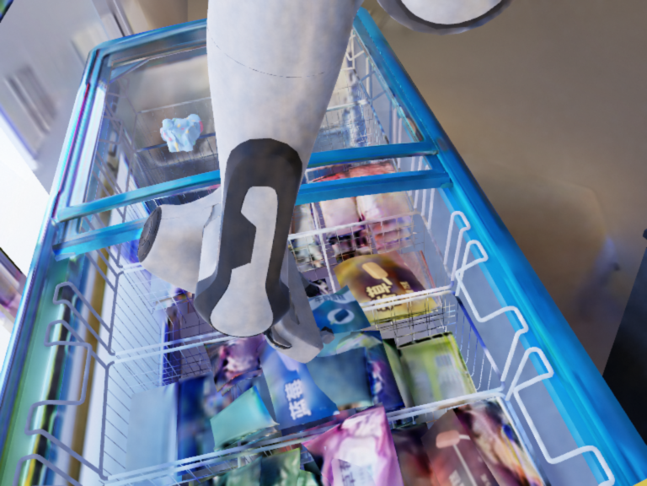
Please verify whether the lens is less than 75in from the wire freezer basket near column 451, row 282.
yep
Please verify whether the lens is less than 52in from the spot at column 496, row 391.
yep
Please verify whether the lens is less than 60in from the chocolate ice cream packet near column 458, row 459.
yep
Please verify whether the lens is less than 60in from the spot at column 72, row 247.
yep
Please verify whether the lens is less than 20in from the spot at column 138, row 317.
nope
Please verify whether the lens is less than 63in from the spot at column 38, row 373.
yep
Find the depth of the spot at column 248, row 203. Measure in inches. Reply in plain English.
Depth: 17.8in.
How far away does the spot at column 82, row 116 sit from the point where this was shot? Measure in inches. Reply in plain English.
41.5in from the camera.
